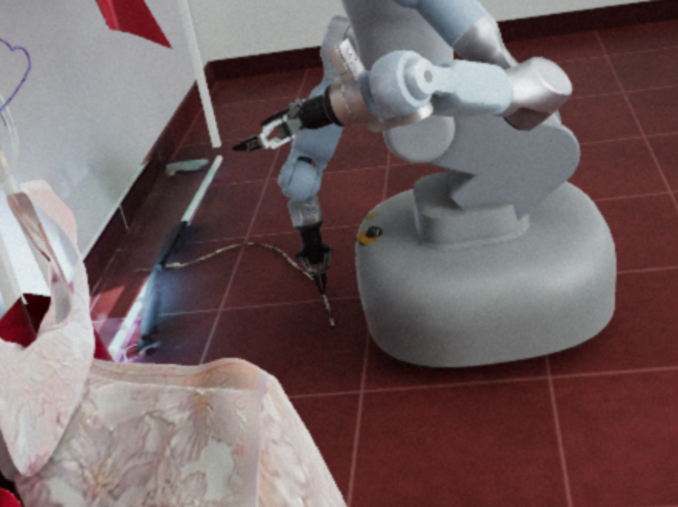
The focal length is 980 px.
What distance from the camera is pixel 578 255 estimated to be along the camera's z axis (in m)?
2.015

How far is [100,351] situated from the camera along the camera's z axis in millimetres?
1283

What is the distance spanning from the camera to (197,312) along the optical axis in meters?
2.553

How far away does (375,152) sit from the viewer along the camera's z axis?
3.292 metres

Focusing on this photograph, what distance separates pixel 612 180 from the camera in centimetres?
282.7

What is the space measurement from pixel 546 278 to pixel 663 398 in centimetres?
32.8

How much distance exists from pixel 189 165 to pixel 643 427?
1.991m

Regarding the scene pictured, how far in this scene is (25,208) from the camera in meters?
1.172

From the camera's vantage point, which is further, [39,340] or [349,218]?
[349,218]

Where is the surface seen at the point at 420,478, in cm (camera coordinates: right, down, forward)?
(15.4, 42.7, 186.6)

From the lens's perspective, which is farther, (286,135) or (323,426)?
(323,426)

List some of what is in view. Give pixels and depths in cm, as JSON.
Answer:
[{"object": "red garment", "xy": [120, 8], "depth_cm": 229.4}]

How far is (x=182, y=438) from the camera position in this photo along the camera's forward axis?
3.413ft

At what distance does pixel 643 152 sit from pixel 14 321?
2.267m

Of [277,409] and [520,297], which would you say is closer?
[277,409]

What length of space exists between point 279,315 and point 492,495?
852mm

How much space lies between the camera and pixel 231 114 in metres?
3.875

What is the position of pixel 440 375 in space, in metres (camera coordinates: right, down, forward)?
(0.221, 0.266, 2.142)
